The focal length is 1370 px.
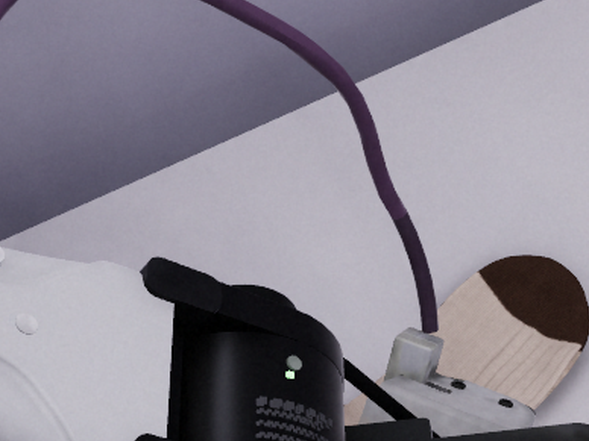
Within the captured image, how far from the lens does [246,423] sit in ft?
1.105

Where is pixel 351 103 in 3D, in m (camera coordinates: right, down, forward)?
(0.019, -0.039, 0.461)

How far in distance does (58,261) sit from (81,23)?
0.459 metres

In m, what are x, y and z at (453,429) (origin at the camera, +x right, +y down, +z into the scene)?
(0.058, 0.077, 0.501)

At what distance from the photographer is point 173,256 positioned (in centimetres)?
77.3

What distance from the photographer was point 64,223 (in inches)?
31.36

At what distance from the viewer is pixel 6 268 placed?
0.323 metres

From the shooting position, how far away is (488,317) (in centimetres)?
71.7

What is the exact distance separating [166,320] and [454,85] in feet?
1.733

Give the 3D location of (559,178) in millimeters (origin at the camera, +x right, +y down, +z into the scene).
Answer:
(153, -25, 783)

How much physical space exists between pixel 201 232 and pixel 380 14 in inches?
7.92

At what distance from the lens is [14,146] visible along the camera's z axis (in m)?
0.811

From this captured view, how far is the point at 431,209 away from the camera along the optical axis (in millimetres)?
777

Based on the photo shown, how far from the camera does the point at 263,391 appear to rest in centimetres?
34.4

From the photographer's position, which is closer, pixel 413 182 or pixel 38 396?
pixel 38 396

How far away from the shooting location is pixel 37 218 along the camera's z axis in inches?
33.81

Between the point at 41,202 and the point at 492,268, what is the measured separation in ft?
0.954

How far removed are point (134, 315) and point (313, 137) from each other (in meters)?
0.497

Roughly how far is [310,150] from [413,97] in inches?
2.93
